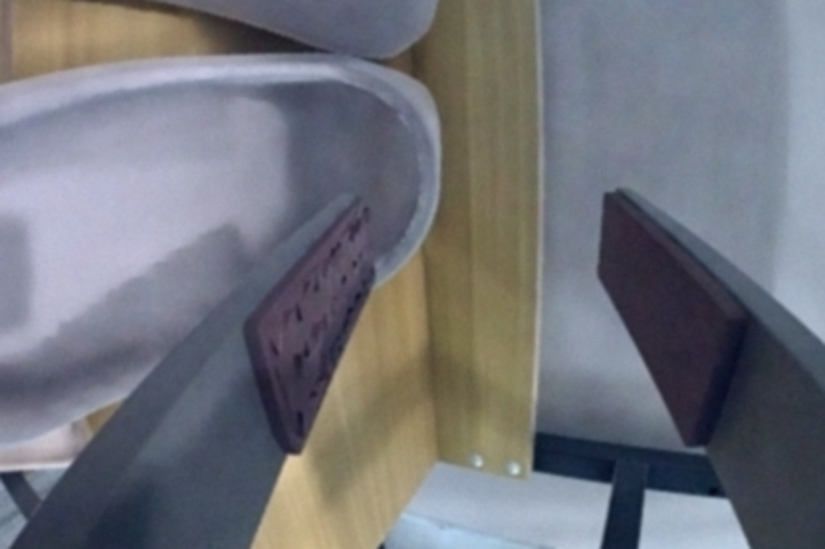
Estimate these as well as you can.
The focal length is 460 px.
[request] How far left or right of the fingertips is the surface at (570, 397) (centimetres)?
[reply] Relative to the jaws, the side-to-side position of the surface at (570, 397) is 7.8 centimetres right.
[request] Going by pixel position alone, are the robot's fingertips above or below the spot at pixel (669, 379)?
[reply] In the picture, the robot's fingertips are above the spot at pixel (669, 379).
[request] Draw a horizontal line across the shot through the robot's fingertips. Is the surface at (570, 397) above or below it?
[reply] The surface at (570, 397) appears below the robot's fingertips in the shot.
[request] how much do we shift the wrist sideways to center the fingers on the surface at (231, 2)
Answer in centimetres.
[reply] Taken left-right from the claw, the surface at (231, 2) is located 8.1 centimetres left.
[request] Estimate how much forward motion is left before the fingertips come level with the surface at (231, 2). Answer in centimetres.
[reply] For the fingertips to be even with the surface at (231, 2), the arm must advance 5.3 centimetres.
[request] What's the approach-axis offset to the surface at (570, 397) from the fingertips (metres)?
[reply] Measured along the approach axis, the fingertips are short of the surface at (570, 397) by 0.198 metres.
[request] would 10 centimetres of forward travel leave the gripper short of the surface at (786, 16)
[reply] yes
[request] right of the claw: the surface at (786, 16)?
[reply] yes
